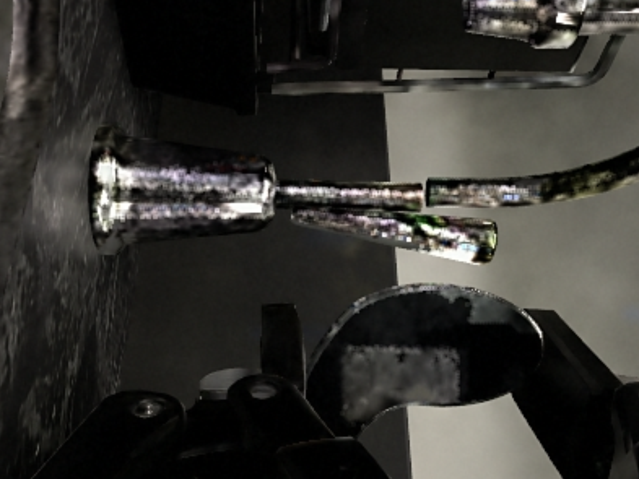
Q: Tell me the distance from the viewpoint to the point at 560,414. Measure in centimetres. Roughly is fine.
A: Somewhere near 15 cm.
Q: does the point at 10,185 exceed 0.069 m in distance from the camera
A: yep
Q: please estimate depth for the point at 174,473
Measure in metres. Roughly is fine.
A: 0.11 m from the camera.
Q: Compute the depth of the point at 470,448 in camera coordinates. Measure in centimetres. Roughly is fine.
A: Maybe 27 cm.
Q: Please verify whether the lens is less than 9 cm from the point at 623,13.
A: nope
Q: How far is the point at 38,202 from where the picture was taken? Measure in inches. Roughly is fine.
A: Roughly 7 in from the viewpoint.
